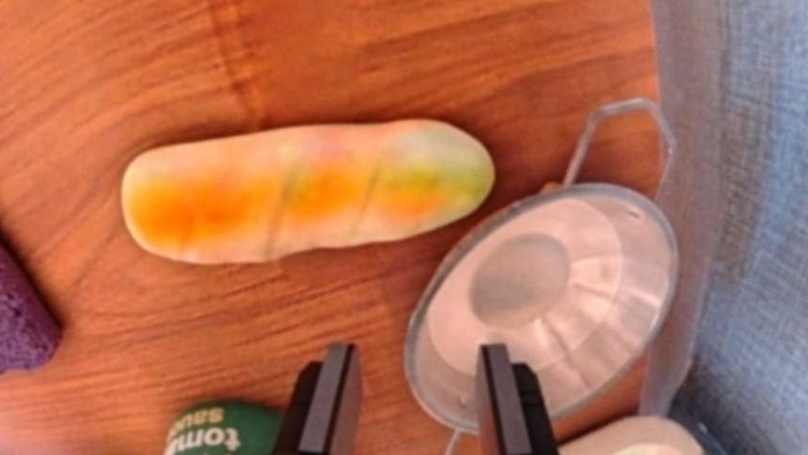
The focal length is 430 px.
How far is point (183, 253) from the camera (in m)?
0.097
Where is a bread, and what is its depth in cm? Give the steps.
Location: (421, 160)
Opposite edges: (299, 127), (317, 247)
Size in pixels = √((317 − 299)² + (247 − 127)²) = 121 px
Physical size ≈ 3.0 cm
Depth = focal length × physical size ÷ size in pixels = 430 × 3.0 ÷ 121 = 10.7 cm
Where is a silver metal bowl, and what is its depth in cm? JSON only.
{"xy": [590, 295], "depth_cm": 16.1}
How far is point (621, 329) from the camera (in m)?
0.155
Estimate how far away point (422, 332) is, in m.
0.135
